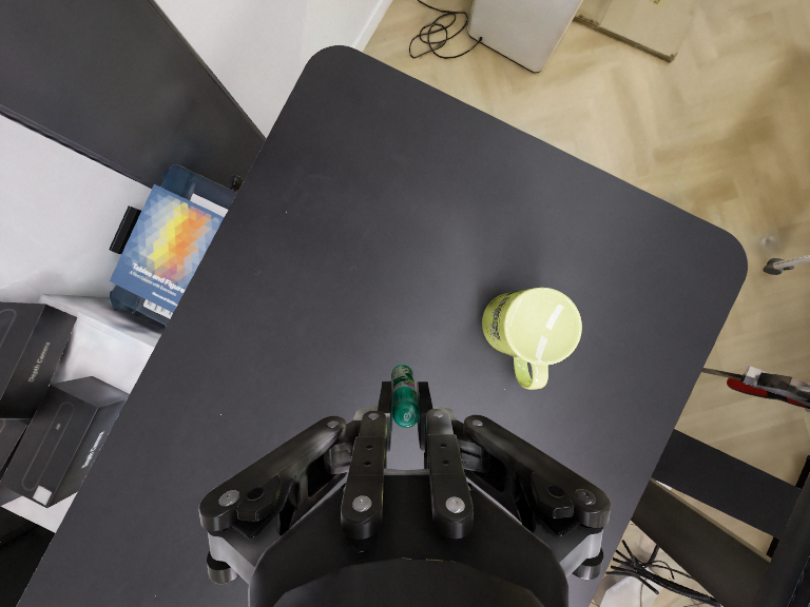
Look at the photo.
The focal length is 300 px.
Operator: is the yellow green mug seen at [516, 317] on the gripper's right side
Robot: yes
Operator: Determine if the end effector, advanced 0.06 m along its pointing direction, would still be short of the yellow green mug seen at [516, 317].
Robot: yes
